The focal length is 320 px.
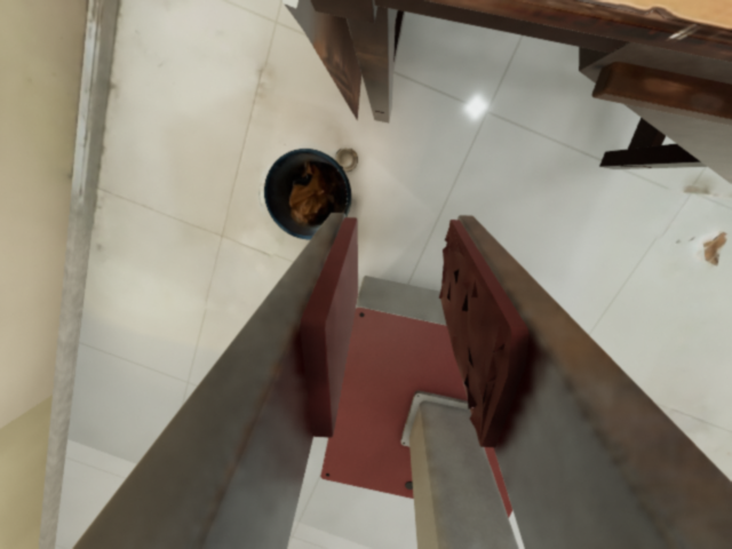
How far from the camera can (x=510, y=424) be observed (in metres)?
0.04

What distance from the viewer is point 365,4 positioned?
218 millimetres

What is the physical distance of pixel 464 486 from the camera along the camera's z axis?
2.000 feet

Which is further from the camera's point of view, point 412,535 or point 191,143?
point 412,535

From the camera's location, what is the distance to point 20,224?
2.914ft

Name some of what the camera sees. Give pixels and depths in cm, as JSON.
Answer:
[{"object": "dark blue waste bin", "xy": [293, 187], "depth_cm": 88.5}]

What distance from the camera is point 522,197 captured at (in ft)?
3.16

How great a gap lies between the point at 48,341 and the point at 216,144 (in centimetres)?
94.4

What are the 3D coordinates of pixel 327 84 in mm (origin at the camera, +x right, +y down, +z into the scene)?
(-110, -549, 911)

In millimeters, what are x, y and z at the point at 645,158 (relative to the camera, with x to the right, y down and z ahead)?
(672, -279, 759)

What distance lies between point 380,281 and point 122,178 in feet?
2.98

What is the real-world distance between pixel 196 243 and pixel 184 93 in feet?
1.50

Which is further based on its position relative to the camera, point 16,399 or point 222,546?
point 16,399

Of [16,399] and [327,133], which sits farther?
[16,399]

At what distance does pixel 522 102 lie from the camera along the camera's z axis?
0.89m

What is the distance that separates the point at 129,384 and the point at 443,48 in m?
1.64

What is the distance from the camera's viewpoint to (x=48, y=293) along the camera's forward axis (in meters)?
1.06

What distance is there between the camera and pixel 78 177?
982mm
